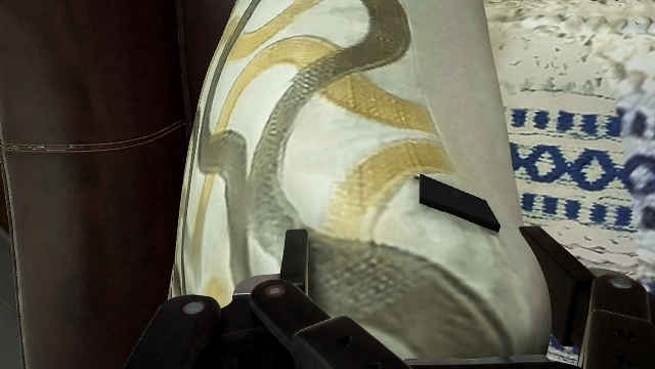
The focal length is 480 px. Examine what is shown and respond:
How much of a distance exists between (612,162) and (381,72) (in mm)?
357

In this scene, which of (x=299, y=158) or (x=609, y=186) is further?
(x=609, y=186)

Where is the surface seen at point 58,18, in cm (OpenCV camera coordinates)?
(-25.4, -15.6, 45.8)

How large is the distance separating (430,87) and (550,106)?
1.043 ft

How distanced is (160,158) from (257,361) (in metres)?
0.53

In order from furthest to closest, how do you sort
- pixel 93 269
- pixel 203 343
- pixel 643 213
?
pixel 93 269 > pixel 643 213 > pixel 203 343

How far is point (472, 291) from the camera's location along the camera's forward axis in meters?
0.11

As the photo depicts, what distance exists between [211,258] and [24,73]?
36.1 centimetres

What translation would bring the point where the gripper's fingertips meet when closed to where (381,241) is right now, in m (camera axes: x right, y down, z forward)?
(-0.013, -0.005, -0.037)

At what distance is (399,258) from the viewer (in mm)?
130

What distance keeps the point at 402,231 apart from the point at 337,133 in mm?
55

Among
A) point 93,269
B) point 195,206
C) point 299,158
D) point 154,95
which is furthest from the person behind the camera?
point 154,95

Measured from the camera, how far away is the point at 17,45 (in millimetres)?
457

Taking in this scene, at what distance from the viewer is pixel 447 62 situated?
0.771 feet

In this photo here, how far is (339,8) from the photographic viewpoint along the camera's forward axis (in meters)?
0.24

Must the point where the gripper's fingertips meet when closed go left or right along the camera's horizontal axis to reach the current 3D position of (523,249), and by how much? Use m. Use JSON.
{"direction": "right", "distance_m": 0.023}

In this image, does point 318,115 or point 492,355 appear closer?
point 492,355

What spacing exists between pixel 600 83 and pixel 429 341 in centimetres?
42.3

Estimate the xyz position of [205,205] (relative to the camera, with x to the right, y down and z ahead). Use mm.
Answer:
(-60, 10, 236)

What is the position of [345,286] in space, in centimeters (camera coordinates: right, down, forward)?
(0.5, 2.9, 14.0)

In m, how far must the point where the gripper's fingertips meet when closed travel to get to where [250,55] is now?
0.14

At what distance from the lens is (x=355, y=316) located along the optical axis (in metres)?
0.14

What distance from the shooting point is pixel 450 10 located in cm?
27.9

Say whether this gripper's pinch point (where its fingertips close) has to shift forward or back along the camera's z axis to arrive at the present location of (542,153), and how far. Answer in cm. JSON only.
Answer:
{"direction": "forward", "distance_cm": 30.6}

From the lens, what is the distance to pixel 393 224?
0.14 m

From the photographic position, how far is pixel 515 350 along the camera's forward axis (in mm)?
109

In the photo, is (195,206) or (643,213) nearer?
(195,206)
